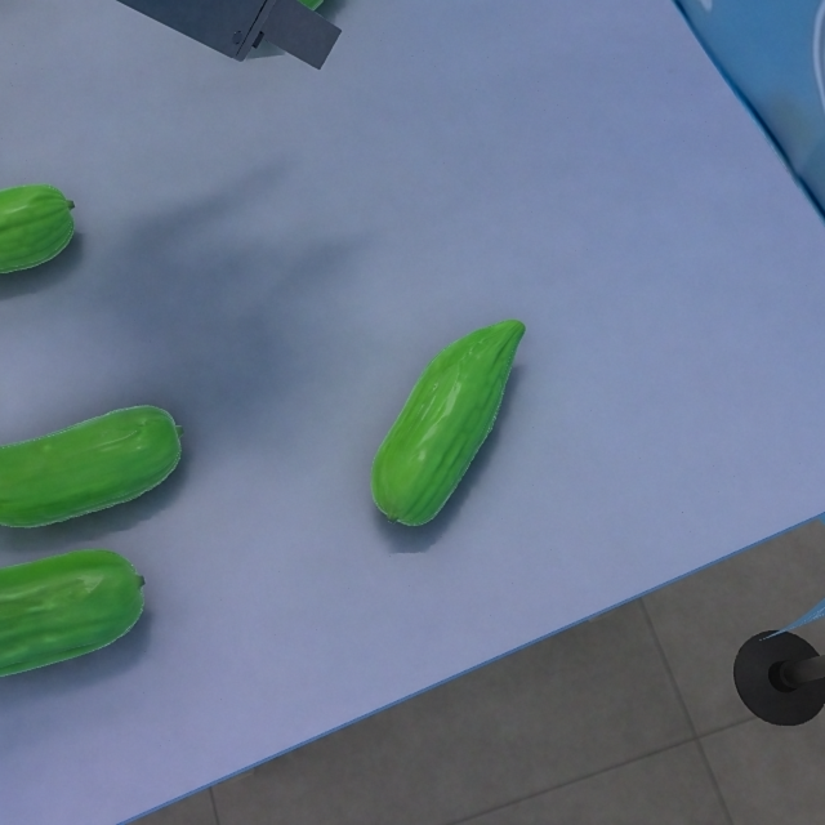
Need to know how long the green bitter melon at 423,429 is before moving on. Answer in m. Leave out the unit.
Answer:
0.129
Is the breadth of the green bitter melon at 423,429 smaller than 0.08 metres? (Y/N)
Answer:
Y
From the camera, how far is the green bitter melon at 423,429 in m? Leave out the unit.
Answer:
0.490
